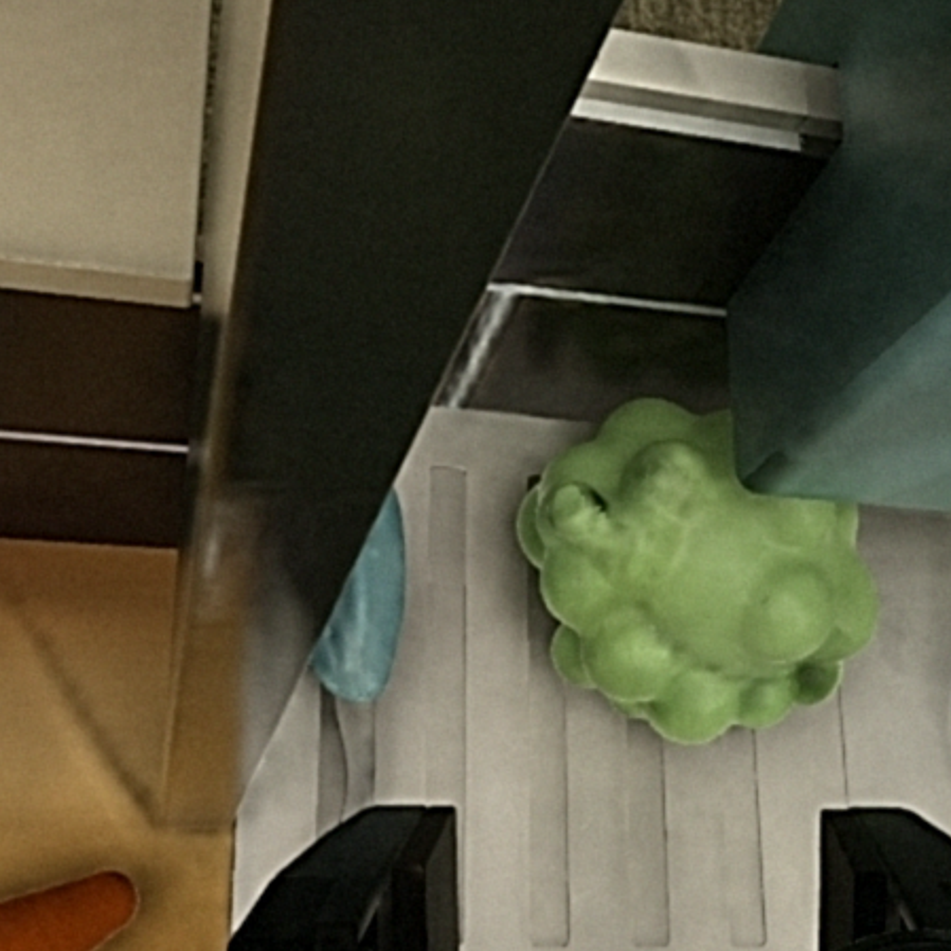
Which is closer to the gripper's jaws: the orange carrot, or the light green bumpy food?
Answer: The light green bumpy food
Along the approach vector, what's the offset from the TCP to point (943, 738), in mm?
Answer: Roughly 85 millimeters
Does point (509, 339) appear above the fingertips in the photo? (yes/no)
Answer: Yes
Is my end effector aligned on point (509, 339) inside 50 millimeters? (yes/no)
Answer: No
